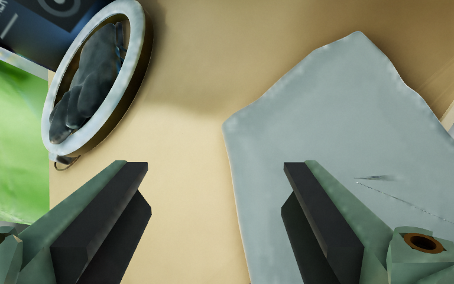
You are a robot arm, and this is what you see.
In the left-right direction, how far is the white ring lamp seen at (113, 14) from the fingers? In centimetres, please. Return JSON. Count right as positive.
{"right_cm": -17.1}
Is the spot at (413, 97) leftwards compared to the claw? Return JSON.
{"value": false}
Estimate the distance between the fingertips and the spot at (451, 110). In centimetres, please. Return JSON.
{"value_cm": 14.5}
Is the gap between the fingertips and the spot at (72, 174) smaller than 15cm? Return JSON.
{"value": false}
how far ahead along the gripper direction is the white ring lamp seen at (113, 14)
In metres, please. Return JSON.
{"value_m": 0.396}
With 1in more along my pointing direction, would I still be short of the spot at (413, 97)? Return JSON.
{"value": true}
